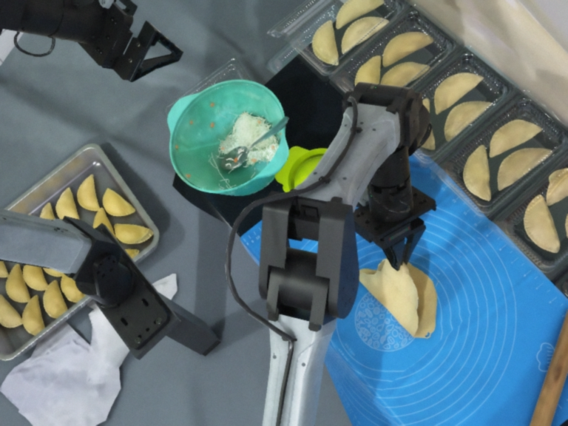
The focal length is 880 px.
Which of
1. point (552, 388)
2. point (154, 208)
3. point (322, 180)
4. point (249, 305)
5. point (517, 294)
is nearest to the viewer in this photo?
point (322, 180)

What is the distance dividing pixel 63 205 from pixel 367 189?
82.7 centimetres

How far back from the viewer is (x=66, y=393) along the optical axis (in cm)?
159.5

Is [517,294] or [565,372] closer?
[565,372]

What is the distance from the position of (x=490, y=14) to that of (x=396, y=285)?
39.4 cm

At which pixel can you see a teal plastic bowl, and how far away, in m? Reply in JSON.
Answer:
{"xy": [222, 106], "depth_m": 1.407}

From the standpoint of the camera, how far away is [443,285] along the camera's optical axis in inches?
49.19

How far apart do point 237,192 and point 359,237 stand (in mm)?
198

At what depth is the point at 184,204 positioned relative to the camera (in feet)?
5.548

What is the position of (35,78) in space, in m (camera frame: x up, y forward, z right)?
(0.297, 1.936, -0.546)

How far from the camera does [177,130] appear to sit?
4.516 ft

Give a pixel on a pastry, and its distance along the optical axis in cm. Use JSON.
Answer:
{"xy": [84, 190], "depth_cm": 175.5}

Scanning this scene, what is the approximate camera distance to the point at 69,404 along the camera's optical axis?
1584mm

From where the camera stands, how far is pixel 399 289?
4.049ft

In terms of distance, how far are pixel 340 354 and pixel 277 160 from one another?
297 mm

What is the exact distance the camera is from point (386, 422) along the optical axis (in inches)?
49.20

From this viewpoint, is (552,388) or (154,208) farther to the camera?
(154,208)

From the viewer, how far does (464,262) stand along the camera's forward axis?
124.9 cm

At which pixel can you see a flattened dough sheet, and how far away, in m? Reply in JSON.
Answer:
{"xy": [416, 305], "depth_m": 1.211}

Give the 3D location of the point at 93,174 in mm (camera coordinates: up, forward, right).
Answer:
(77, 1787, -387)
